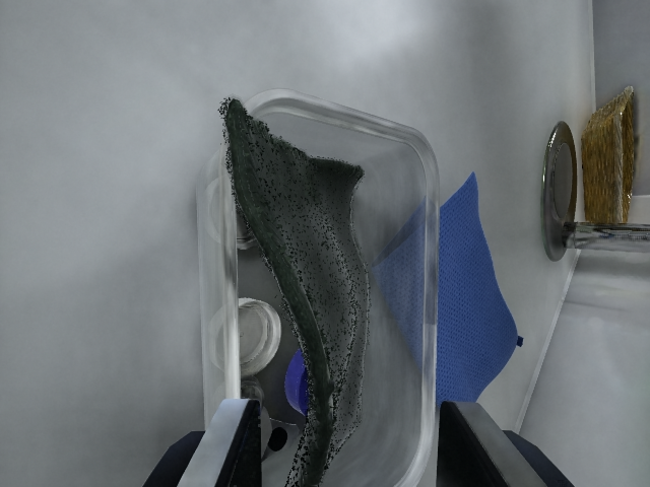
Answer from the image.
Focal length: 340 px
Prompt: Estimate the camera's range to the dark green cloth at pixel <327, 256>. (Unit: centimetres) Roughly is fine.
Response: 11 cm

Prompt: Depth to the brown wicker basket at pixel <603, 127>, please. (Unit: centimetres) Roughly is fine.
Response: 60 cm

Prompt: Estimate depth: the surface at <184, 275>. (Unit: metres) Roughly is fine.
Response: 0.14 m

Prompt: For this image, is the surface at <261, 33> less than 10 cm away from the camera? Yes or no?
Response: no

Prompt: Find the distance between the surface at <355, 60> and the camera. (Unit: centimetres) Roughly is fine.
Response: 20 cm

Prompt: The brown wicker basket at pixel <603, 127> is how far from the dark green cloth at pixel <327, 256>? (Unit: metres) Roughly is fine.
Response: 0.72 m

